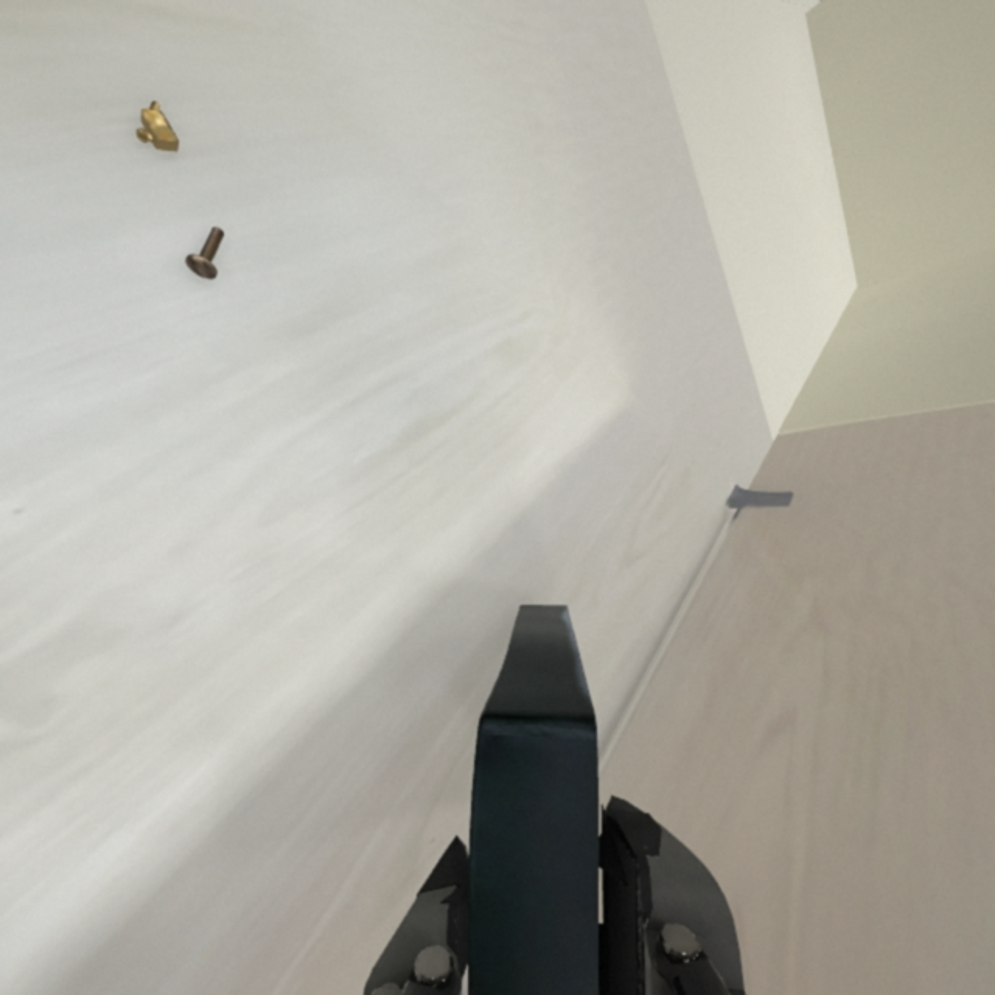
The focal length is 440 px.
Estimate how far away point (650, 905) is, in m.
0.10
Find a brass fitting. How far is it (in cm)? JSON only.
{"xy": [151, 120], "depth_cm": 17.8}
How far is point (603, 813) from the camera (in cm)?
12.9
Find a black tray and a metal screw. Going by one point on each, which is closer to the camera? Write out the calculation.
Black tray: at (558, 771), depth ≈ 11.7 cm
Metal screw: at (195, 261), depth ≈ 18.4 cm
Compare the depths: 11.7 < 18.4
Answer: black tray
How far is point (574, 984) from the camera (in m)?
0.11
